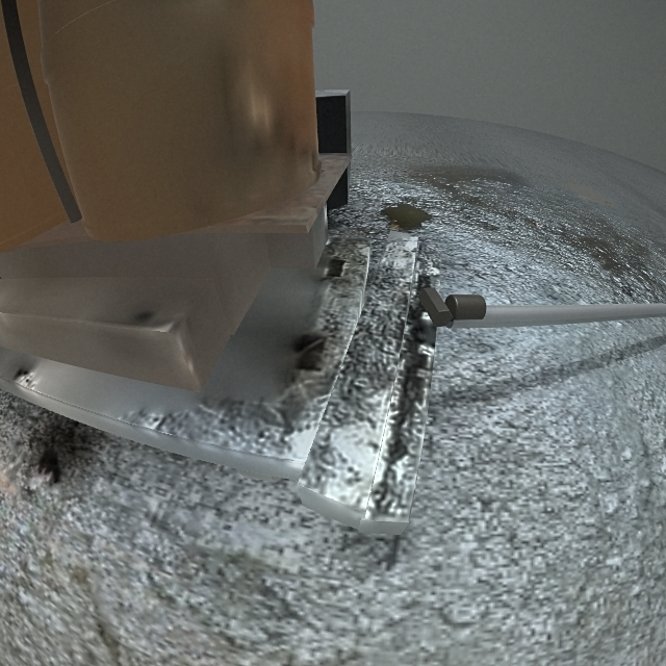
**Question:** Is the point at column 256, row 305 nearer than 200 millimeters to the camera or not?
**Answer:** Nope

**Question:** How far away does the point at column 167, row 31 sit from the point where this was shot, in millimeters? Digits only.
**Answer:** 101

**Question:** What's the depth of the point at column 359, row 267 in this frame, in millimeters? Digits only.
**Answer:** 351

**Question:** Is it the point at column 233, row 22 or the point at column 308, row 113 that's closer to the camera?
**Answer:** point at column 233, row 22

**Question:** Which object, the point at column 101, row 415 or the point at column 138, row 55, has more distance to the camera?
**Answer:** point at column 101, row 415

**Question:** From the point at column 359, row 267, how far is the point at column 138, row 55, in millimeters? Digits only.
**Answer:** 279

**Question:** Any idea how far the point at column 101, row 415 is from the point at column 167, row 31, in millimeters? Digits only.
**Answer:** 251

